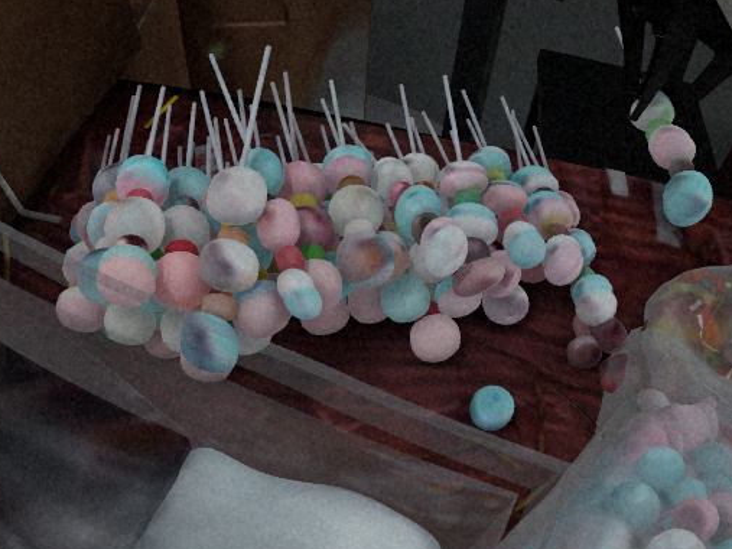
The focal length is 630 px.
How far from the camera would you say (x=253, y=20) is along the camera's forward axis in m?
1.130

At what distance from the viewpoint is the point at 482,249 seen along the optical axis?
0.358 meters

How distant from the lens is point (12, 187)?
0.425 m

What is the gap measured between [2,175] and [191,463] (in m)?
0.275

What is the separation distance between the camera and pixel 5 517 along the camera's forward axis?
0.264 m

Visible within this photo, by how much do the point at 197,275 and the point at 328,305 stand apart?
6.8cm

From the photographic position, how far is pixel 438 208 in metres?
0.359

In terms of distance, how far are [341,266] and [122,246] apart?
4.38 inches

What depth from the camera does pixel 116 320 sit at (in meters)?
0.334

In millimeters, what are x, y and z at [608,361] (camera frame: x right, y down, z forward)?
(144, 54, 356)

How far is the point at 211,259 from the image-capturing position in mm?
288

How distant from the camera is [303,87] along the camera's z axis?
50.33 inches

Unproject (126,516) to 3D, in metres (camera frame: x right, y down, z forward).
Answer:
(-0.115, 0.118, 0.275)

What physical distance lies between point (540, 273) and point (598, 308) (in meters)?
0.053

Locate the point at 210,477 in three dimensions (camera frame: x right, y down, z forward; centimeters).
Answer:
(-7.2, 9.5, 27.9)

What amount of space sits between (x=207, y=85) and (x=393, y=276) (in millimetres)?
1023

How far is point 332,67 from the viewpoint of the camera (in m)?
1.246
